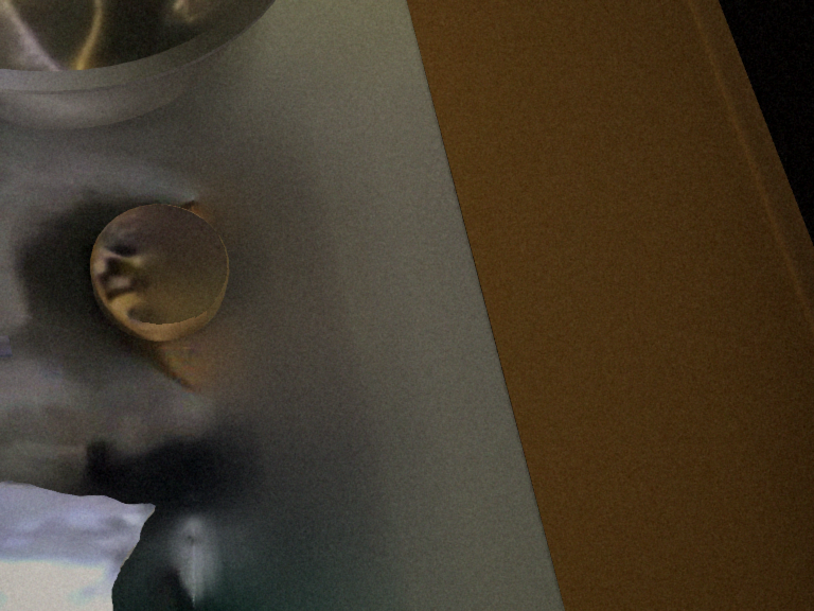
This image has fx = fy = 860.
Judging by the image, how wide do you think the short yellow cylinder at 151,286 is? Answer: 0.059m.
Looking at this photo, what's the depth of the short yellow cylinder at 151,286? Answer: 0.376m.
